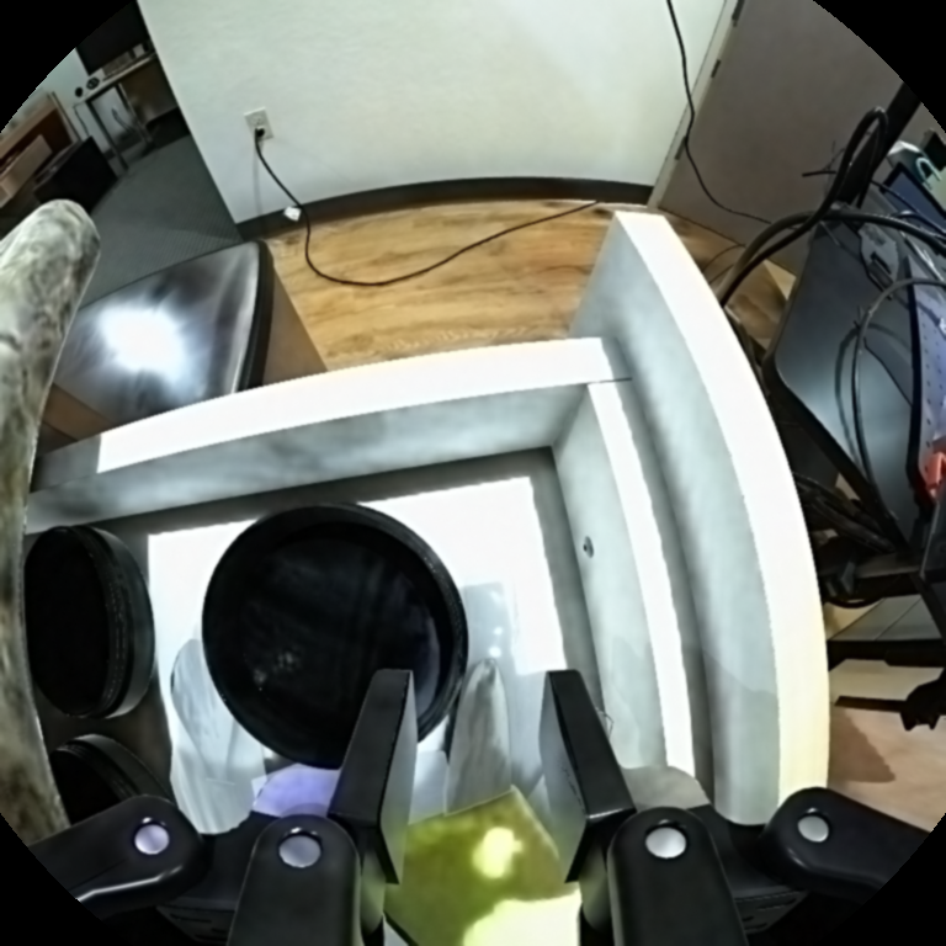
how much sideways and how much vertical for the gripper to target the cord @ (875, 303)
Translate 273 millimetres to the right and 153 millimetres up.
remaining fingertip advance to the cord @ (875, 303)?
102 millimetres along the approach axis.
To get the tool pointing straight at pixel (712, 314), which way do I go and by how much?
Roughly 63 millimetres to the right and 88 millimetres up.
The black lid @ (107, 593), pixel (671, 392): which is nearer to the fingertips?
The closer one is pixel (671, 392).
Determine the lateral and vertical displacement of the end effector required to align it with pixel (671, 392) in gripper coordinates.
To center pixel (671, 392) on the tool axis, the gripper moves 52 millimetres to the right and 66 millimetres up.
